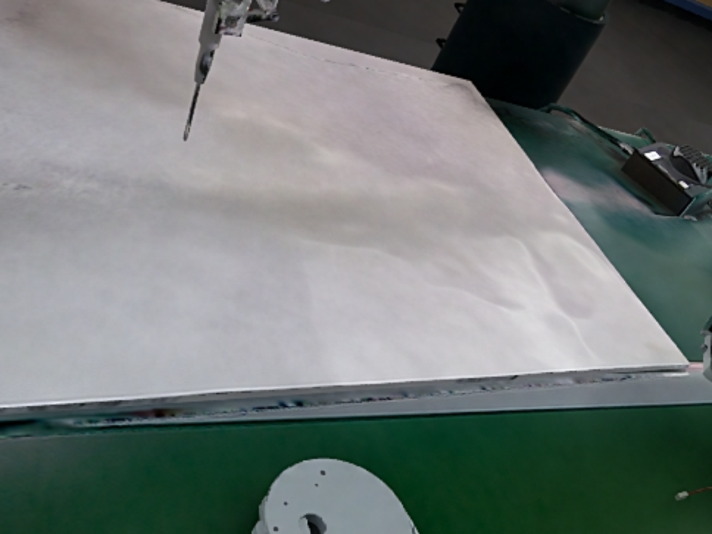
Query: distance camera the white mat at column 33, row 290
Give it in inches.
Result: ~16.5 inches
Query: Next: the spot at pixel column 627, row 411 or the spot at pixel column 698, row 284, which is closer to the camera?
Result: The spot at pixel column 627, row 411
Query: Of the spot at pixel column 58, row 264 and the spot at pixel column 517, row 342, which has the smaller depth?
Result: The spot at pixel column 58, row 264
